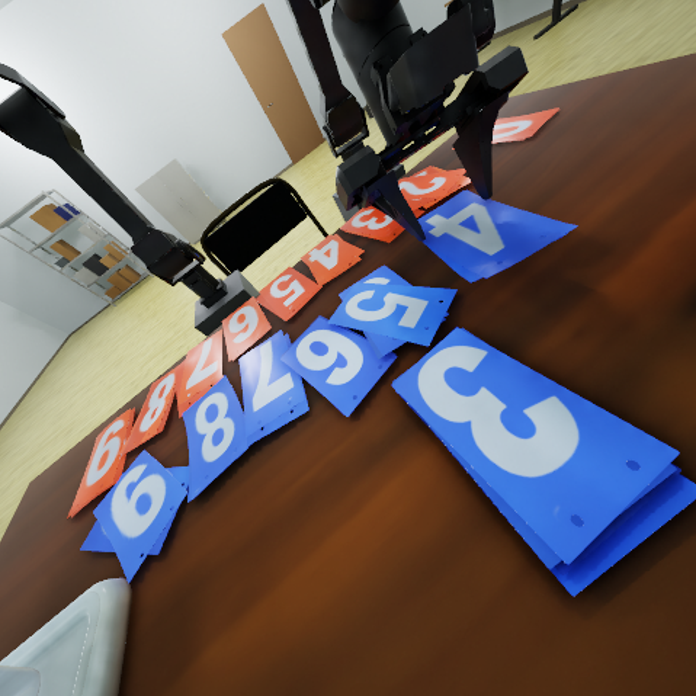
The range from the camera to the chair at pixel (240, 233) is 95 cm.
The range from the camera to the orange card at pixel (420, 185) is 43 cm.
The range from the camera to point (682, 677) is 10 cm.
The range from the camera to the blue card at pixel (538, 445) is 15 cm.
